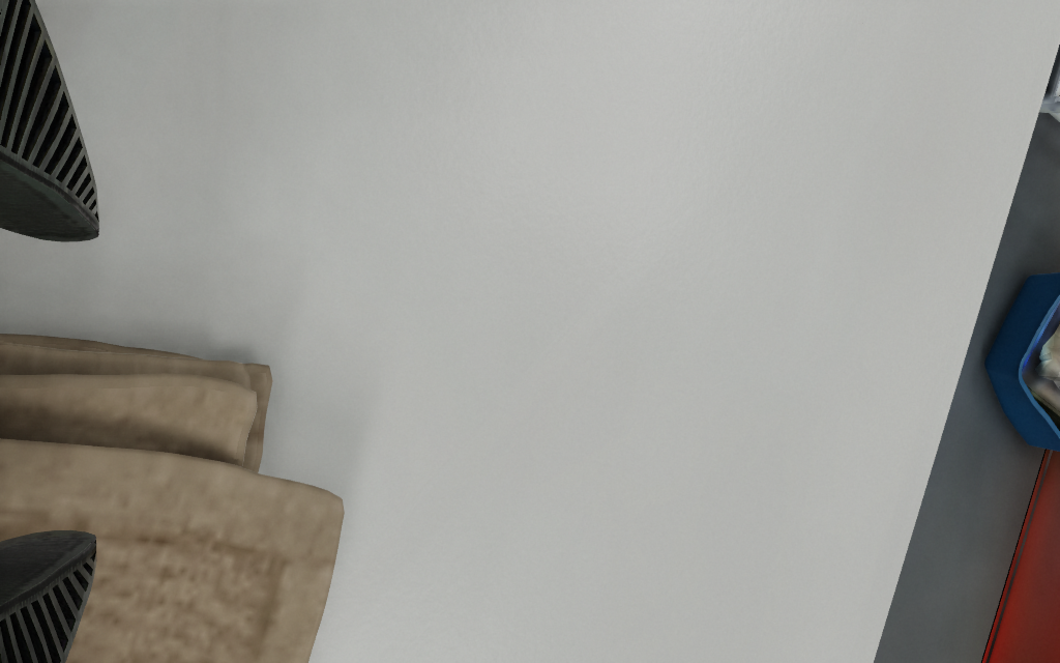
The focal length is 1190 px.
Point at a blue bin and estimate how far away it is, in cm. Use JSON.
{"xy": [1028, 318], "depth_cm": 187.7}
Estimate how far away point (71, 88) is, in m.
0.28
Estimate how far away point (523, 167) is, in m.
0.35
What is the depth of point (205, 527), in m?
0.26
